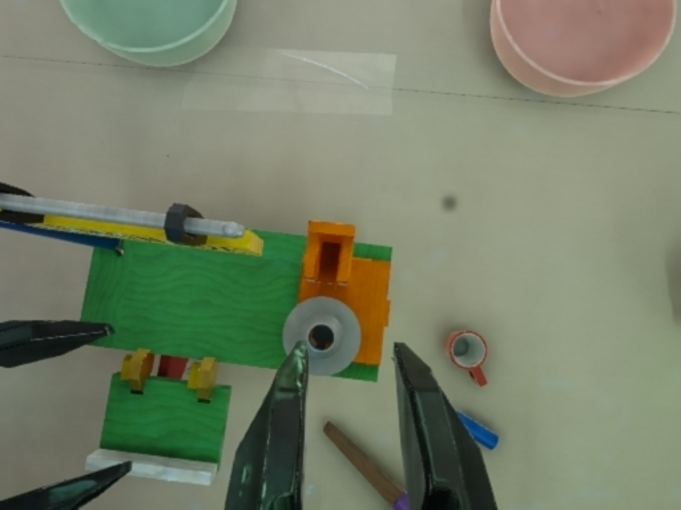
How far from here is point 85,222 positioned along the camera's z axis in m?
0.148

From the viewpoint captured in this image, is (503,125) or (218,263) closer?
(218,263)

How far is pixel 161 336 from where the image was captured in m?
0.241

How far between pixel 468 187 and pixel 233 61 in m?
0.227

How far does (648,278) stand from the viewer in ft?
1.075

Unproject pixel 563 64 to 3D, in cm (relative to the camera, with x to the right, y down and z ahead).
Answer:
(18.9, -16.2, 34.1)

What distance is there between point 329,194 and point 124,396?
0.203 meters

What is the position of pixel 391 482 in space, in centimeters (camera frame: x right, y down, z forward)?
(3.8, 16.9, 29.8)

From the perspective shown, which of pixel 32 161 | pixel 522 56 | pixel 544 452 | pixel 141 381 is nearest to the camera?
pixel 141 381

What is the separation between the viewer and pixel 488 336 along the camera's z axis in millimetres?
322

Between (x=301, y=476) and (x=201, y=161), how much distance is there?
11.70 inches

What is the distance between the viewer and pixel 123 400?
0.780 ft

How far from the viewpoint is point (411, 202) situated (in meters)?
0.333

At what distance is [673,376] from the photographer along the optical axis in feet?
1.049

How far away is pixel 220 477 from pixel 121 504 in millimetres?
77

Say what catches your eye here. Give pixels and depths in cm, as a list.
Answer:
- pole (113, 215): 12.6 cm
- mug (466, 355): 31.4 cm
- purple brown bar (383, 484): 29.7 cm
- juicer (349, 322): 19.3 cm

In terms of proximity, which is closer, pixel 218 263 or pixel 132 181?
pixel 218 263

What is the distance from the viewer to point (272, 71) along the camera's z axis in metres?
0.343
